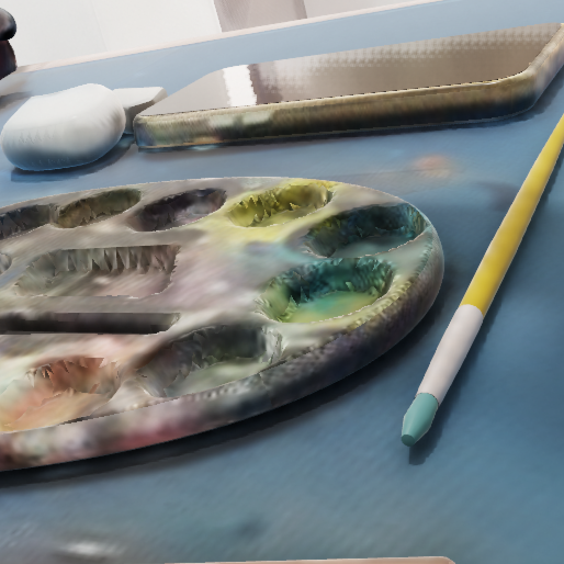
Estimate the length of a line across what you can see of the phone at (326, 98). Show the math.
True size ≈ 15.6 cm
Edge pixels: (132, 125), (561, 66)
Size in pixels = √((561 − 132)² + (125 − 66)²) = 433 px
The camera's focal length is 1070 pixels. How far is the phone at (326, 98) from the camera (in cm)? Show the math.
Distance from the camera = focal length × true size ÷ size in pixels = 1070 × 15.6 ÷ 433 = 38.5 cm
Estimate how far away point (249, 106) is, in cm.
38.2
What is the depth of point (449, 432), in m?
0.18
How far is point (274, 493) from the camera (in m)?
0.18
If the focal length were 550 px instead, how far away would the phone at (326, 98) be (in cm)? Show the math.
Distance from the camera = focal length × true size ÷ size in pixels = 550 × 15.6 ÷ 433 = 19.8 cm
